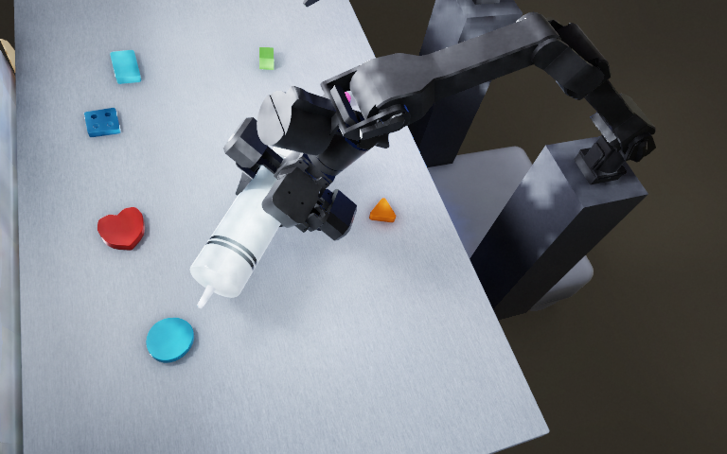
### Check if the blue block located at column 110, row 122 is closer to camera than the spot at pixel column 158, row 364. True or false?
False.

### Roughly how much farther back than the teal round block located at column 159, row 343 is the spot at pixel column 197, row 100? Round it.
~9 inches.

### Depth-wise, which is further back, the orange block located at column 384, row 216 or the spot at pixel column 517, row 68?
The orange block located at column 384, row 216.

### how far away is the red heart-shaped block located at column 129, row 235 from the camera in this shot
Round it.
~29 inches.

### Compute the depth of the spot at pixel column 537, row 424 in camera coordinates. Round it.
~27 inches.

